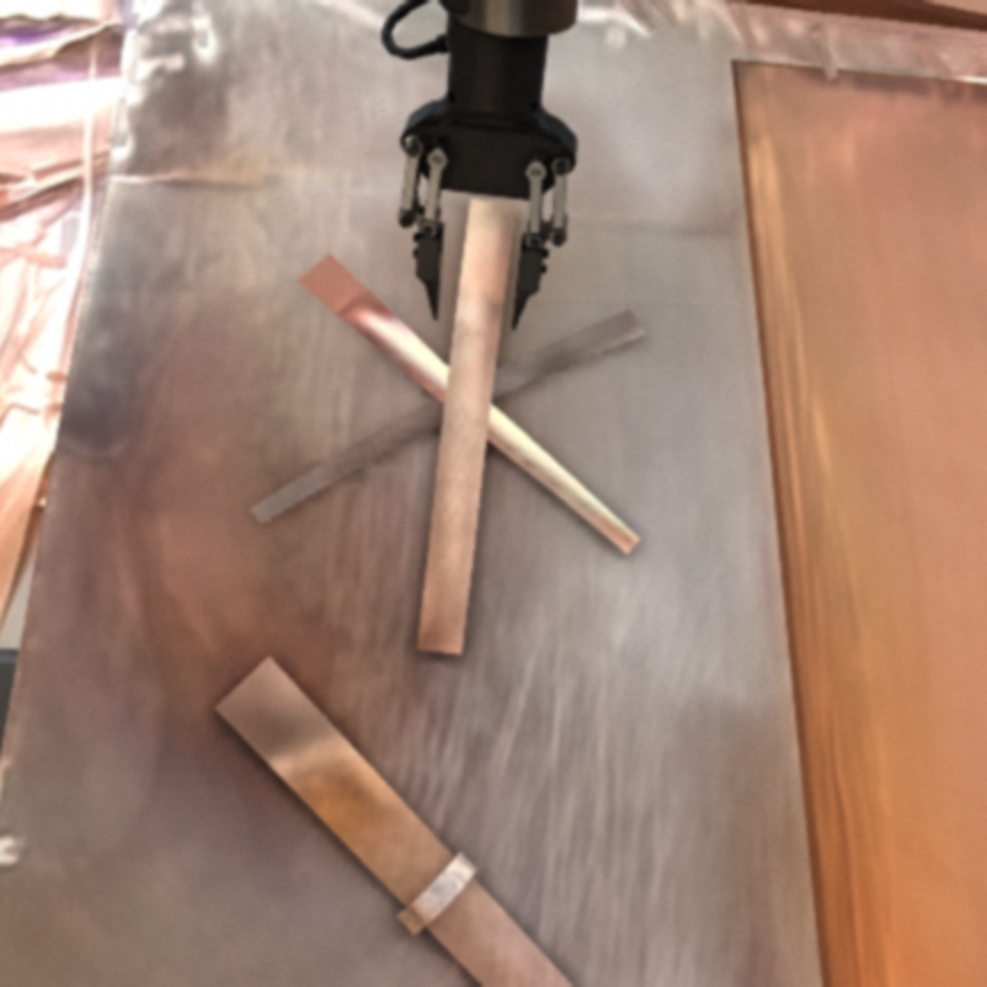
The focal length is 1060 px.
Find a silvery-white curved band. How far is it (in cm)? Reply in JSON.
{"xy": [464, 869], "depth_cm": 54.4}
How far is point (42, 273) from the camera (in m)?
1.473
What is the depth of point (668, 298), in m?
0.677
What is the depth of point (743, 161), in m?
0.718
